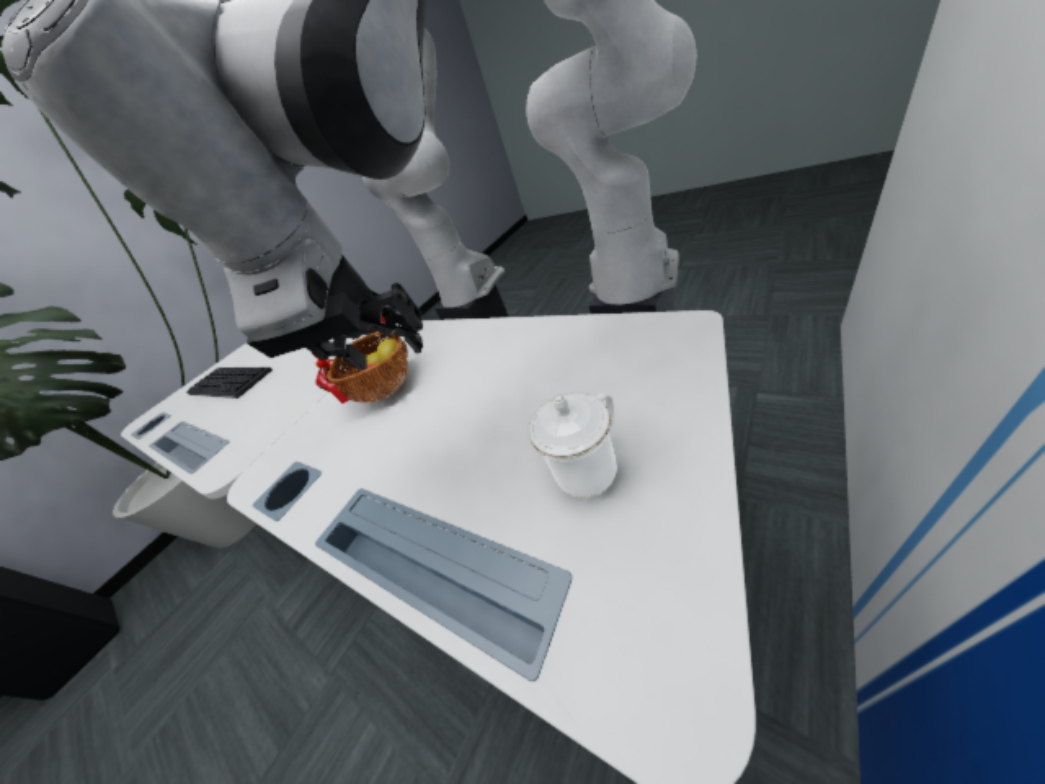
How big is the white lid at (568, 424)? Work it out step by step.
Real size ≈ 8.9 cm
Endpoints: (529, 424), (609, 424)
Apparent size = 609 − 529 = 80 px
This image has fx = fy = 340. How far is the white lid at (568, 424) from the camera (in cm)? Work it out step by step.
Depth = focal length × real size / apparent size = 340 × 8.9 / 80 = 37.8 cm
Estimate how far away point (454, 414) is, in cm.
61.8
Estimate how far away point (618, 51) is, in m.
0.445
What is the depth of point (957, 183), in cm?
61.9
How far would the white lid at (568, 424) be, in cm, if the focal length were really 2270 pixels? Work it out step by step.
Depth = focal length × real size / apparent size = 2270 × 8.9 / 80 = 252.5 cm
